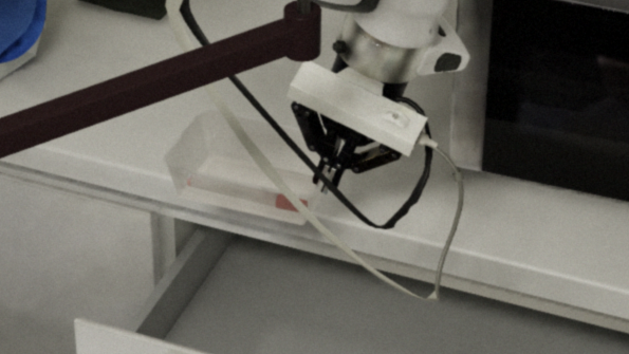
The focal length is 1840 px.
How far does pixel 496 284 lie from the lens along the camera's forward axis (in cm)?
199.7

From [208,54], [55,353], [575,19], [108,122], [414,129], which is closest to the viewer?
[208,54]

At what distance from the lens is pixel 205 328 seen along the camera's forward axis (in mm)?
2172

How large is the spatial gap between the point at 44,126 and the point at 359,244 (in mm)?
679

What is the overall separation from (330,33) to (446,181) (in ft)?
1.108

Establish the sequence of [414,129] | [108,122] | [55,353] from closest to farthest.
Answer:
[414,129]
[108,122]
[55,353]

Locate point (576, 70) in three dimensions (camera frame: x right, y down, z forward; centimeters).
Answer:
(27.8, -11.3, 195.7)

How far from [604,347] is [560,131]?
0.961ft

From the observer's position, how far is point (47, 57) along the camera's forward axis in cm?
228.8

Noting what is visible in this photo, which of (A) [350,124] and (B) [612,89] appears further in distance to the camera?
(B) [612,89]

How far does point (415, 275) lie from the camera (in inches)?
81.20

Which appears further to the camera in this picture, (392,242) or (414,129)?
(392,242)

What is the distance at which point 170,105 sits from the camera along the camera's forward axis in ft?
7.239

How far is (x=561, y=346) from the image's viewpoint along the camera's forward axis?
2150mm

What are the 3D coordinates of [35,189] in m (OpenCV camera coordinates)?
(-0.331, 0.015, 2.185)

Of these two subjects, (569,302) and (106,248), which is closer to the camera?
(569,302)

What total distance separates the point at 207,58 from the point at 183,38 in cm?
32.3

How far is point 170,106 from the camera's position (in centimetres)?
220.5

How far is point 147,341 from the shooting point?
6.435 feet

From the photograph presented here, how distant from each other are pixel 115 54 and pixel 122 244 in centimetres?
26.0

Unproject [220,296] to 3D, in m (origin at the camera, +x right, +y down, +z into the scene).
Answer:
(-0.113, 0.144, 2.218)

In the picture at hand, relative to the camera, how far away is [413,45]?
5.699ft

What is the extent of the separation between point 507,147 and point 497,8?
0.177 metres
